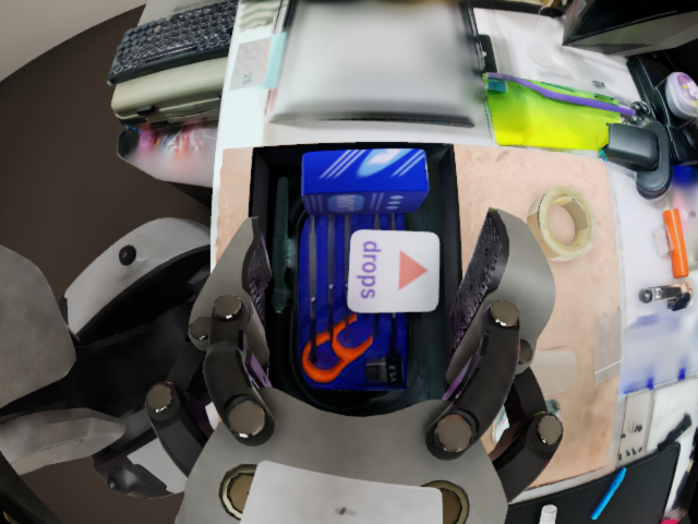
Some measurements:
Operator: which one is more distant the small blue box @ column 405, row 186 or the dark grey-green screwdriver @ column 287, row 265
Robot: the dark grey-green screwdriver
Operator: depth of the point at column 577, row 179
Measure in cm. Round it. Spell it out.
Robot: twenty-five centimetres
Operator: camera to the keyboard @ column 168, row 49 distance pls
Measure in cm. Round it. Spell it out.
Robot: forty-six centimetres
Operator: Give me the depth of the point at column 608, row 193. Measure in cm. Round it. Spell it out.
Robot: twenty-four centimetres
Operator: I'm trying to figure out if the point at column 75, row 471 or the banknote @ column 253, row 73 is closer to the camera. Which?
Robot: the banknote @ column 253, row 73
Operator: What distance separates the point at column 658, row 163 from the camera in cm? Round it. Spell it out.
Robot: twenty-three centimetres
